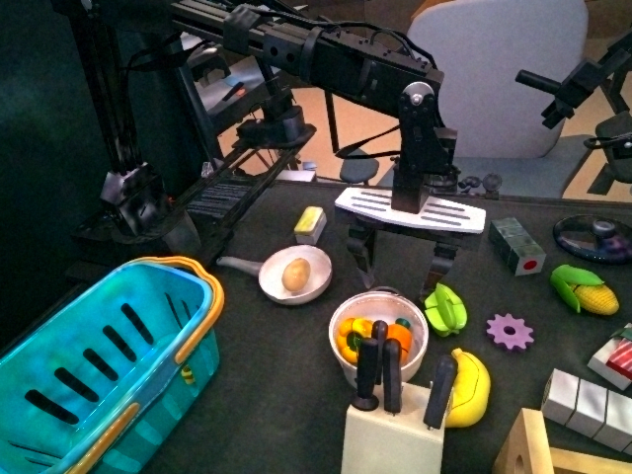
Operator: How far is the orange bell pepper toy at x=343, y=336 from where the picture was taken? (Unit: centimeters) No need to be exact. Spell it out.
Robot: Forty-two centimetres.
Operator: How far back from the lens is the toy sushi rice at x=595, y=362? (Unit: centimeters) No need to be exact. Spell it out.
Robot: Thirty-eight centimetres.
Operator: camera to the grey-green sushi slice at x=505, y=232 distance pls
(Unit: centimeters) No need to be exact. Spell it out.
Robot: Fifty-three centimetres.
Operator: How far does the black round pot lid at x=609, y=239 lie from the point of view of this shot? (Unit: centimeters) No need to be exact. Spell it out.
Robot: Fifty-one centimetres.
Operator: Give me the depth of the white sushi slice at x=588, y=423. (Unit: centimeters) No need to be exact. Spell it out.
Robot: Thirty-three centimetres.
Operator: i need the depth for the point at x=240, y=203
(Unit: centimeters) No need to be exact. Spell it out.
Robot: Seventy-seven centimetres.
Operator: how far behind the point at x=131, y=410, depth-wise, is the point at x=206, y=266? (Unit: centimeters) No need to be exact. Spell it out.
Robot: Twenty-eight centimetres.
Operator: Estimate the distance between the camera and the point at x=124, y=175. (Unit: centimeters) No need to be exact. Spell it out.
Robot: Fifty-one centimetres.
